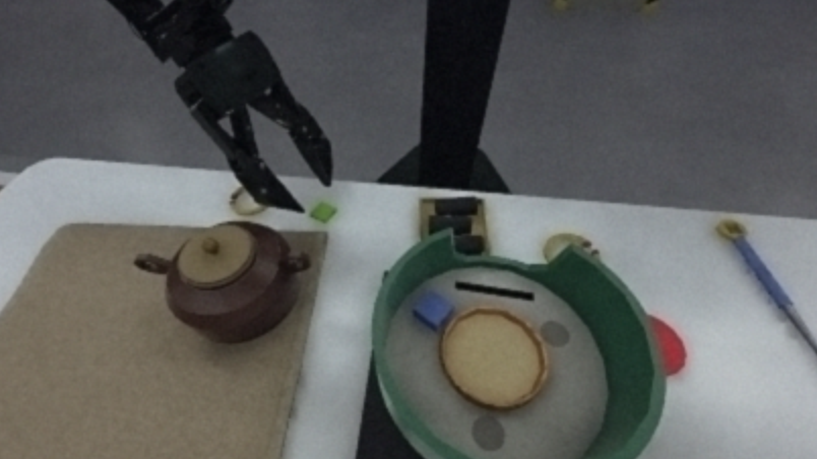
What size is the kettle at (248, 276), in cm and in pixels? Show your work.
Actual span ≈ 12.5 cm
Opposite edges: (168, 307), (307, 254)
Apparent span = √((307 − 168)² + (307 − 254)²) = 149 px
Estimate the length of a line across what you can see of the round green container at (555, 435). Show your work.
Actual span ≈ 16.9 cm
Opposite edges: (372, 346), (666, 386)
Apparent span = √((666 − 372)² + (386 − 346)²) = 297 px
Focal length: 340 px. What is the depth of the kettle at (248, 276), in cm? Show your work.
Depth = focal length × actual span / apparent span = 340 × 12.5 / 149 = 28.5 cm
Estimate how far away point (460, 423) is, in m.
0.234
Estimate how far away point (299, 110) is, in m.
0.373
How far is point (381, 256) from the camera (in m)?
0.383
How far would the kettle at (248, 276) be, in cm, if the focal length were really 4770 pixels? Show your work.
Depth = focal length × actual span / apparent span = 4770 × 12.5 / 149 = 400.2 cm
